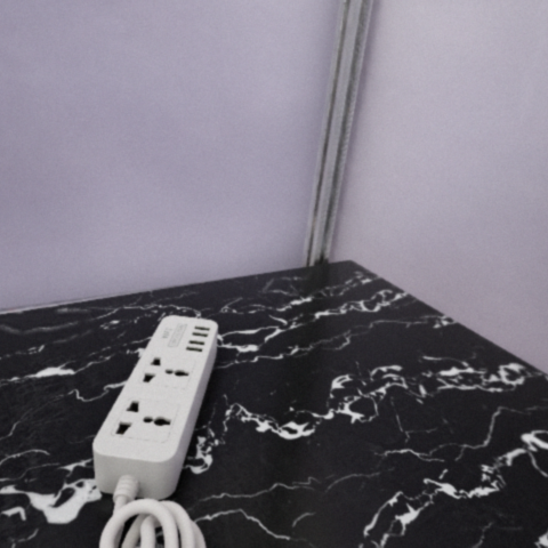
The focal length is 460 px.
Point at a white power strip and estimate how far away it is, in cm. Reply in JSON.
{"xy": [133, 434], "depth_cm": 27.0}
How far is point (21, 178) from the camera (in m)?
0.465
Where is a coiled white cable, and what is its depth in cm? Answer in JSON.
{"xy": [161, 516], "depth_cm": 22.4}
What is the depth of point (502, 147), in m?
0.451
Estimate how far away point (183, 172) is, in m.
0.550
